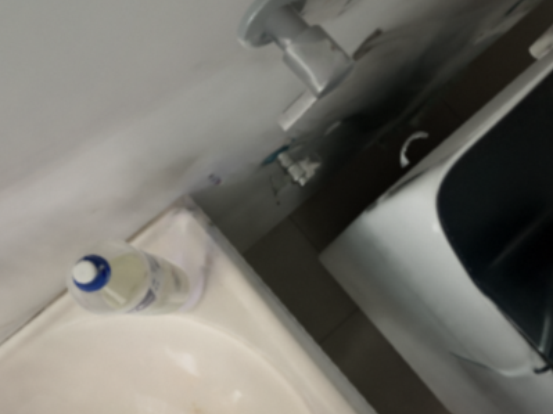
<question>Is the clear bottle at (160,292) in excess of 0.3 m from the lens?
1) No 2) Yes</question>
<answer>2) Yes</answer>
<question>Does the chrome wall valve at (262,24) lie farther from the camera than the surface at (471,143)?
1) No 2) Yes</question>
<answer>1) No</answer>
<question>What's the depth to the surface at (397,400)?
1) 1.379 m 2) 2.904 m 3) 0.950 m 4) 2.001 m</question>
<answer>1) 1.379 m</answer>
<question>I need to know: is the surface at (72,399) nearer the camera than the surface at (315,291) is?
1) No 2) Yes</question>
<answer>2) Yes</answer>
